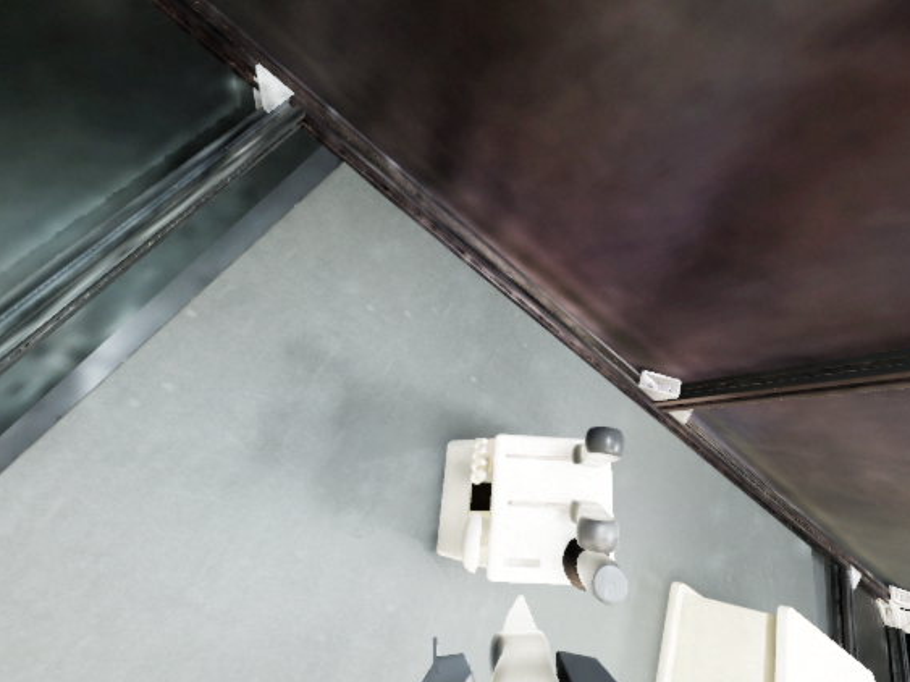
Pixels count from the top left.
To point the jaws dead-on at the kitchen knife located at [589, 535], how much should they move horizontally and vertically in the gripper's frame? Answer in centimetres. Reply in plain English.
Aligning the claw with the kitchen knife located at [589, 535] in gripper coordinates takes 2.9 cm right and 2.2 cm down.
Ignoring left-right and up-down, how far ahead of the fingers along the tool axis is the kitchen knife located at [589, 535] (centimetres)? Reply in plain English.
To be level with the kitchen knife located at [589, 535], the gripper must still advance 7.6 cm.
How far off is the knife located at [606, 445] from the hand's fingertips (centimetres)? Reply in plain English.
The distance separating the knife located at [606, 445] from the fingertips is 10.0 cm.
